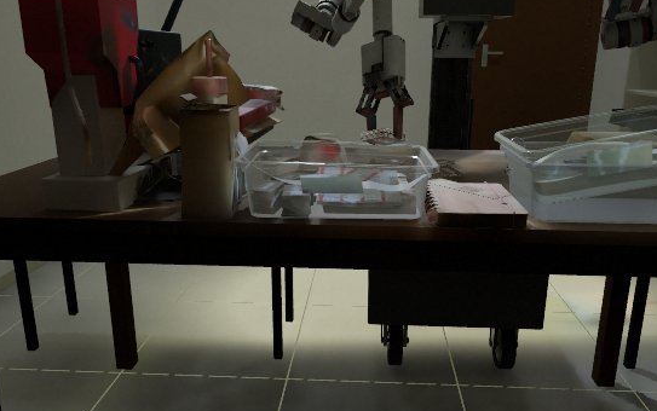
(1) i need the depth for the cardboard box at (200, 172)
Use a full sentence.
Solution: Relative to the camera, the cardboard box at (200, 172) sits at a depth of 97.8 cm.
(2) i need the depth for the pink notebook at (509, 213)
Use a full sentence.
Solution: Relative to the camera, the pink notebook at (509, 213) sits at a depth of 94.0 cm.
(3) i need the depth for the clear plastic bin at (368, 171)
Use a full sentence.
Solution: Relative to the camera, the clear plastic bin at (368, 171) sits at a depth of 94.6 cm.
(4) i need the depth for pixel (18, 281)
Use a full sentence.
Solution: Relative to the camera, pixel (18, 281) sits at a depth of 193.7 cm.
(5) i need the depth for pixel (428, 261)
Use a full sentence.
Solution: Relative to the camera, pixel (428, 261) sits at a depth of 101.6 cm.
